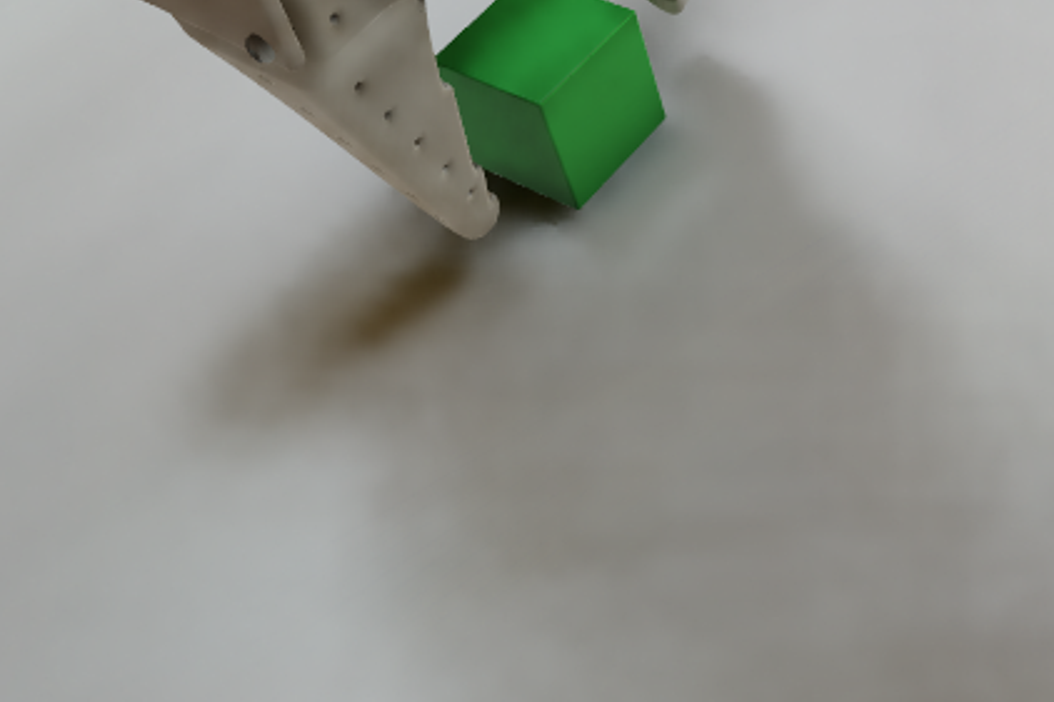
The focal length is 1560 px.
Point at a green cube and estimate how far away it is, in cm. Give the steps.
Location: (558, 113)
Endpoints: (477, 15), (628, 157)
Span in pixels = sqrt((628 - 477)^2 + (157 - 15)^2) = 207 px
Real span ≈ 3.5 cm
Distance from the camera = focal length * real span / span in pixels = 1560 * 3.5 / 207 = 26.4 cm
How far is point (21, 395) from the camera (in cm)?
25.7
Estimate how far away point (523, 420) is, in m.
0.24
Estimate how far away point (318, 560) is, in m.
0.23
